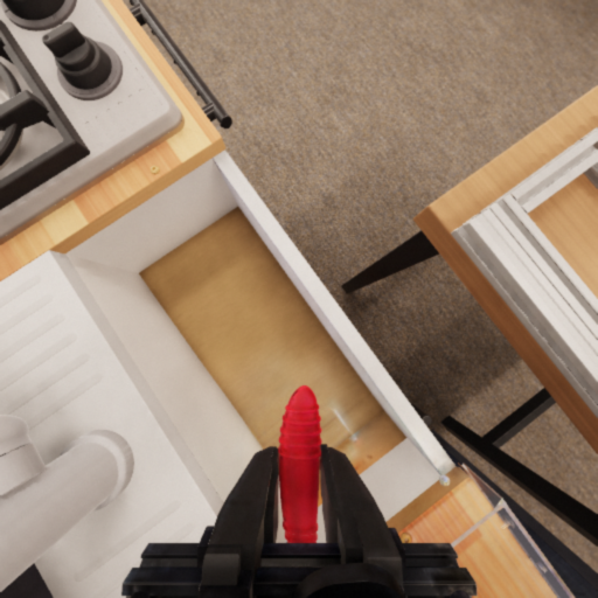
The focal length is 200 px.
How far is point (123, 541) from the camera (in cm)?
14.1
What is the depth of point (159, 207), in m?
0.187
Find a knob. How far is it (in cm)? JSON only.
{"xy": [88, 72], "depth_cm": 14.6}
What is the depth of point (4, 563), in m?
0.086
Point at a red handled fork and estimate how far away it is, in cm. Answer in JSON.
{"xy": [299, 464], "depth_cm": 9.7}
